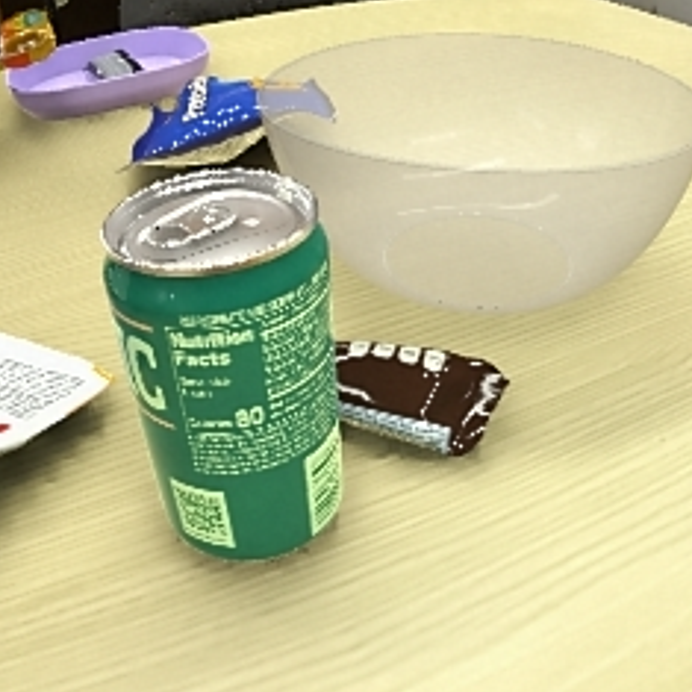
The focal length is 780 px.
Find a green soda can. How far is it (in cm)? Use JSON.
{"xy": [239, 463], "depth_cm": 19.7}
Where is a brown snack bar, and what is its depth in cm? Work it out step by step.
Position in the image: (390, 390)
Edges: (403, 441), (426, 347)
Span in the image = √((426 − 403)² + (441 − 347)²) = 97 px
True span ≈ 3.3 cm
Distance from the camera = focal length × true span ÷ span in the image = 780 × 3.3 ÷ 97 = 26.5 cm
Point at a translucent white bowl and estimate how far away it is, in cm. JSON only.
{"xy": [404, 139], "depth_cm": 41.4}
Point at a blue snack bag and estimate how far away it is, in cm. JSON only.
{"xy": [234, 116], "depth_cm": 43.0}
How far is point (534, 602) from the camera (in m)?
0.213
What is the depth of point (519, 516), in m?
0.240
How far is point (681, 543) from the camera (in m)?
0.225
